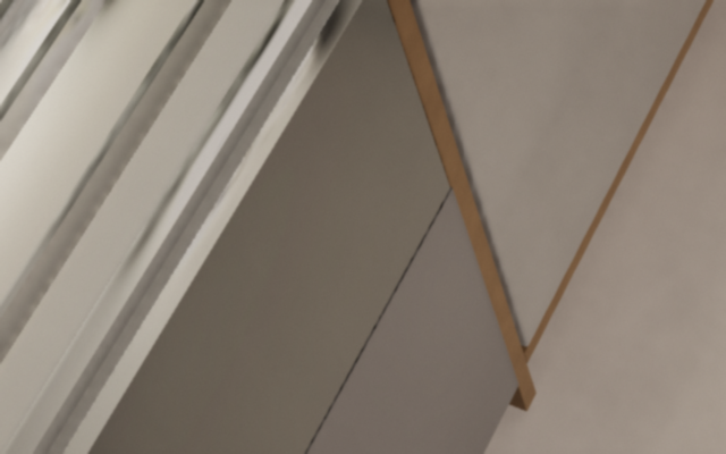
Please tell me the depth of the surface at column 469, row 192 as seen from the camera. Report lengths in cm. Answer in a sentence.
The distance between the lens and the surface at column 469, row 192 is 72.9 cm.
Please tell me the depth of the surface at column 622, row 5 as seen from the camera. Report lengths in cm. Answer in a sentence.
The distance between the lens and the surface at column 622, row 5 is 81.0 cm.
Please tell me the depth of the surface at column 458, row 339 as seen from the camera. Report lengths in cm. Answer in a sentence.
The distance between the lens and the surface at column 458, row 339 is 76.7 cm.
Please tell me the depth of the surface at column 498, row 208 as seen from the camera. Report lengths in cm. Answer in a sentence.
The distance between the lens and the surface at column 498, row 208 is 75.9 cm.
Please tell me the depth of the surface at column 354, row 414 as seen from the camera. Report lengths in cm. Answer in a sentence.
The distance between the lens and the surface at column 354, row 414 is 69.8 cm.
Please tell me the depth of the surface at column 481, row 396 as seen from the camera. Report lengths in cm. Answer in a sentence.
The distance between the lens and the surface at column 481, row 396 is 81.3 cm.
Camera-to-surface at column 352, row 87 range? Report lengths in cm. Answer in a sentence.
The surface at column 352, row 87 appears at a camera distance of 60.9 cm.
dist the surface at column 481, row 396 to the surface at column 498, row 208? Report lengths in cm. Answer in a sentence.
The actual distance between the surface at column 481, row 396 and the surface at column 498, row 208 is close to 9.4 cm.
